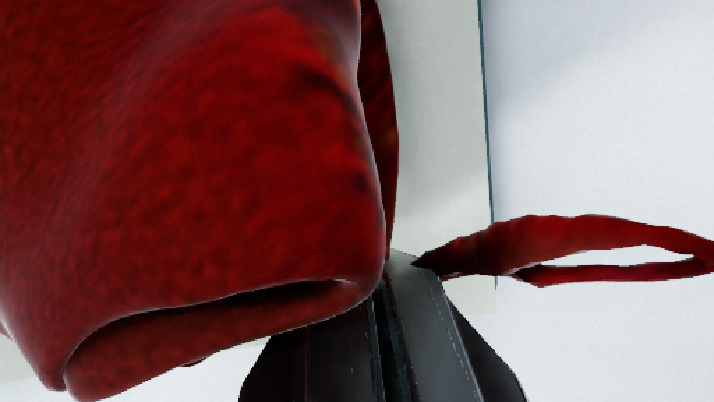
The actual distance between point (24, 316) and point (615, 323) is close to 5 inches.
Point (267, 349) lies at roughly 3 inches from the camera.
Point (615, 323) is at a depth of 5 inches.
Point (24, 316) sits 3 inches from the camera.
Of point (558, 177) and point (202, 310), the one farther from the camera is point (558, 177).
